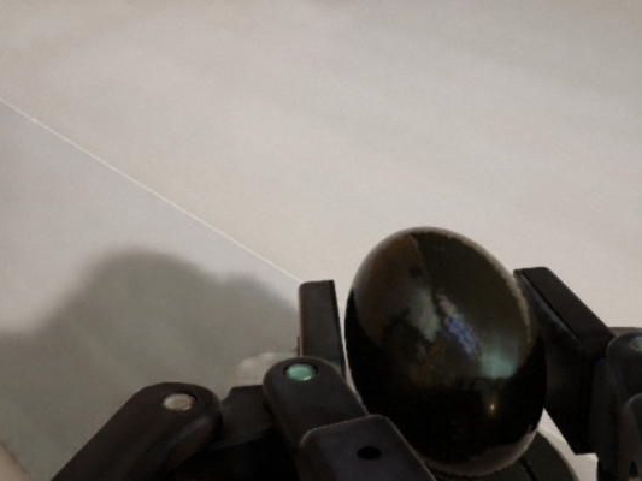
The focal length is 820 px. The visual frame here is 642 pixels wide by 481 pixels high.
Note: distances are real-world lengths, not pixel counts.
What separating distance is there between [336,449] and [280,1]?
0.448 m

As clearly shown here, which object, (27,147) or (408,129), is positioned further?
(408,129)

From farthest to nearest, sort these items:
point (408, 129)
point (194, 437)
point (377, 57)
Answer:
point (377, 57)
point (408, 129)
point (194, 437)

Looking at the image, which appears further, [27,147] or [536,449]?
[27,147]

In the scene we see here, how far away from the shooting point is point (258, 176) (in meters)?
0.332

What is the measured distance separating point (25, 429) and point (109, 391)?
23 millimetres

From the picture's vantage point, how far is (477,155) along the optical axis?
34.2cm

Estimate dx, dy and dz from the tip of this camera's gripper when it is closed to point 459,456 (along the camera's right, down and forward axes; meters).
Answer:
(0.000, 0.018, -0.043)

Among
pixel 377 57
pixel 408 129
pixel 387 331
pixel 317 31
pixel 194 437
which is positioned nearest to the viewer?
pixel 194 437

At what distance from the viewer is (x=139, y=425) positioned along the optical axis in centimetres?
11.2

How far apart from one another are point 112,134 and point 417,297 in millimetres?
260

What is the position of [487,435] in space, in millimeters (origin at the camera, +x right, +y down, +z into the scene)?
(26, 30, 127)

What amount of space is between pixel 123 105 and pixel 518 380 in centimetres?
30.2

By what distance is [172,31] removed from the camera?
471 mm

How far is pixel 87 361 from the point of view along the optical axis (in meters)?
0.224

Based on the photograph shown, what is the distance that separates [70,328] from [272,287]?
0.061 metres

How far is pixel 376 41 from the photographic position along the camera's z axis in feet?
1.476

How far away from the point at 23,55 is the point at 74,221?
204 mm

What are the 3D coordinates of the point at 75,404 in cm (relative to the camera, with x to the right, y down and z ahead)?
(-6.4, 4.3, 21.1)

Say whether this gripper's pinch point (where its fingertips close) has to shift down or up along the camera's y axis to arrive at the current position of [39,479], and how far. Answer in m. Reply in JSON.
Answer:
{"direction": "down", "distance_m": 0.041}

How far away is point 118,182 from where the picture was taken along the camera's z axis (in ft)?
1.000

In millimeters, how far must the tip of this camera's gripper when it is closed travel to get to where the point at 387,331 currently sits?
36

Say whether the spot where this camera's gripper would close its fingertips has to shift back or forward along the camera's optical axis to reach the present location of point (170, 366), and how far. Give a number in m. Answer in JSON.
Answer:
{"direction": "forward", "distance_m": 0.050}

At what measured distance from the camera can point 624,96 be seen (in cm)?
38.5

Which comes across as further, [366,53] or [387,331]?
[366,53]

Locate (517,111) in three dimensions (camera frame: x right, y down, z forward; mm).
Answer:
(90, -59, 375)

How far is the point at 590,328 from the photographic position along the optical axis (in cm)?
13.8
